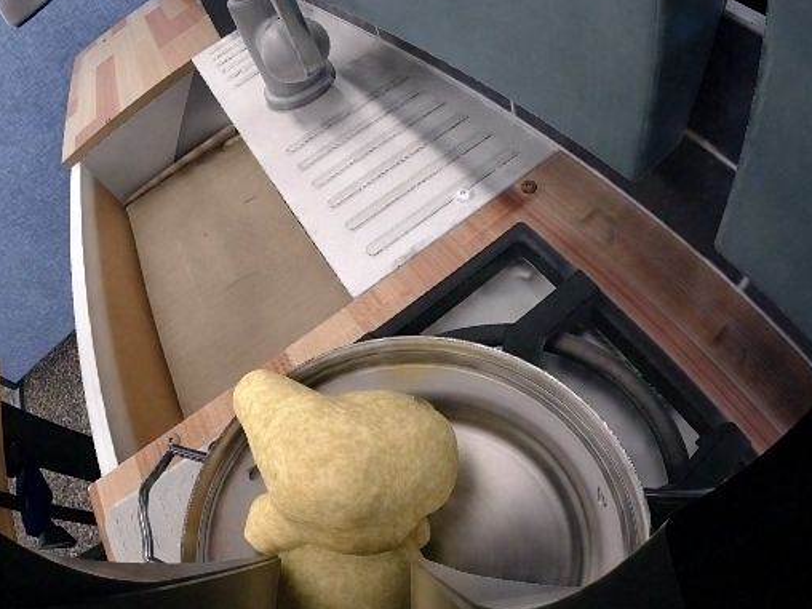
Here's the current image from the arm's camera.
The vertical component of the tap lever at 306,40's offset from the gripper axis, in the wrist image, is 6 in up.
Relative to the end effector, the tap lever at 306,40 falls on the left.
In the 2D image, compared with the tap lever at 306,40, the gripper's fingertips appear lower.
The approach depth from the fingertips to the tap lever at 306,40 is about 6 in.
